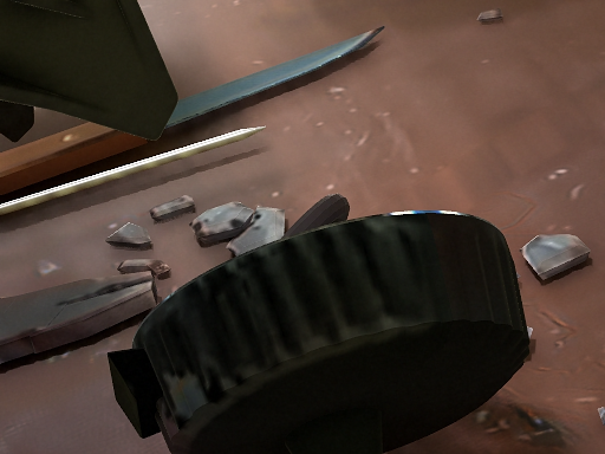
What is the true 3D distance from the point at (192,352) to the gray shard @ (231,222)?
23.6 cm
Of the two, the gray shard @ (231,222) and the black ribbed disc @ (407,365), which is closest to the camera?
the black ribbed disc
how far is it the black ribbed disc @ (407,365) to the point at (370,371)
1.2 cm
Compare the depth of the point at (192,352) and the point at (50,341). Which is farther?
the point at (50,341)
